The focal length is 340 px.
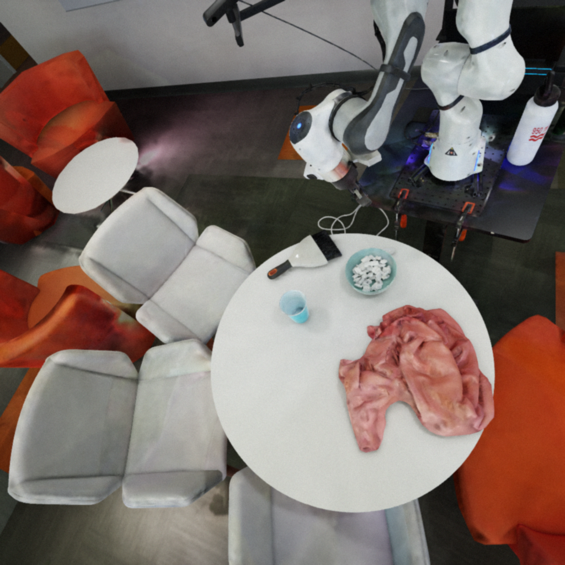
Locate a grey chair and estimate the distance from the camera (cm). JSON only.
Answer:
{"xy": [61, 435], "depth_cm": 128.3}

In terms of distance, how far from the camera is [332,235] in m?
1.342

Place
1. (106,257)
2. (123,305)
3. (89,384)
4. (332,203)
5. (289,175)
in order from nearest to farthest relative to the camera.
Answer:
(89,384), (106,257), (123,305), (332,203), (289,175)

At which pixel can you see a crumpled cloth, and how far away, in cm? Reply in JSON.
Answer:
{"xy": [411, 351], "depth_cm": 97.1}

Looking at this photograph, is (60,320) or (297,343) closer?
(297,343)

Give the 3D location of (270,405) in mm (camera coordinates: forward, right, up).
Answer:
(1108, -40, -397)

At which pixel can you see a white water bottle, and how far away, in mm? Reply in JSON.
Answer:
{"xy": [541, 120], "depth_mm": 1002}

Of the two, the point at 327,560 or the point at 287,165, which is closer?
the point at 327,560

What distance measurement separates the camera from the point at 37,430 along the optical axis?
122.9 centimetres

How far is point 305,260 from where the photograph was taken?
50.42 inches

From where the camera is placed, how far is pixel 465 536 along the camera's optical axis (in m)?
1.394

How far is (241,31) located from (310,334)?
1061 mm

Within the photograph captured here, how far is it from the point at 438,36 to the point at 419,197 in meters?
0.943

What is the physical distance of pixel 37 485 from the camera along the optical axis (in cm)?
115.5

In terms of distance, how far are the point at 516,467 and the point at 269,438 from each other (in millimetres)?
812

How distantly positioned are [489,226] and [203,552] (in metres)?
1.862

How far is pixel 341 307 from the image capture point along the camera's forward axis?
119.3cm

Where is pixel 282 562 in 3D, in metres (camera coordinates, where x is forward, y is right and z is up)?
(1.147, -0.001, -0.938)

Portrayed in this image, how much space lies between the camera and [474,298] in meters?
1.814

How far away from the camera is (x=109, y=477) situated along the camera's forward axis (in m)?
1.363

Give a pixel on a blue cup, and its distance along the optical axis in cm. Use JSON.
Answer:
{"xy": [295, 306], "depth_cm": 122.2}
